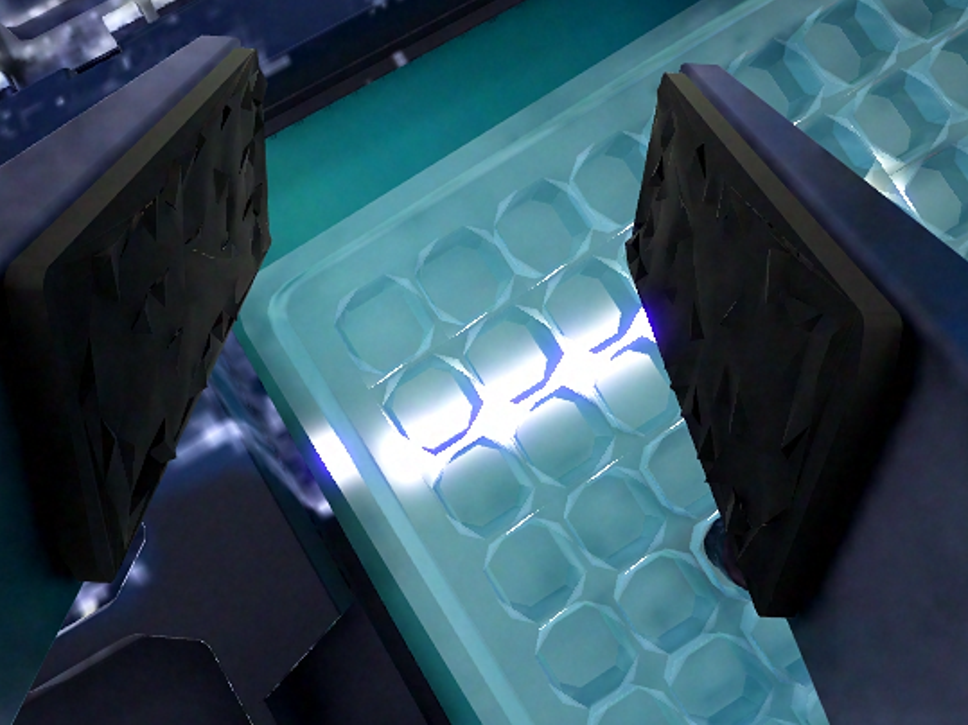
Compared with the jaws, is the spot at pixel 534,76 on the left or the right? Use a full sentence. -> The lateral correction needed for the spot at pixel 534,76 is to the right.
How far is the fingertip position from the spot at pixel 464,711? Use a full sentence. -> Measured at the fingertips, my distance to the spot at pixel 464,711 is 4.9 inches.
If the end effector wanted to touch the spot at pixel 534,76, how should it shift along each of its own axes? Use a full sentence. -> The TCP reaches the spot at pixel 534,76 after a tool-frame translation of 0.6 inches to the right, 0.6 inches down and 3.9 inches forward.
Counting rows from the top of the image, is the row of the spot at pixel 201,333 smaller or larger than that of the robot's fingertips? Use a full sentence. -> The row number is larger for the spot at pixel 201,333.
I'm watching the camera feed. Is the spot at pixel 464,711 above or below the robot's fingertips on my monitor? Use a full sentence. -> The spot at pixel 464,711 appears below the robot's fingertips in the camera image.
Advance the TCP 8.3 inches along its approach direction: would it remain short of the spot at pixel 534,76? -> no
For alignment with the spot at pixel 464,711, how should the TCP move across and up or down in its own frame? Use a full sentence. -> Aligning the claw with the spot at pixel 464,711 in the tool frame takes 0.1 inches to the right and 4.8 inches down.
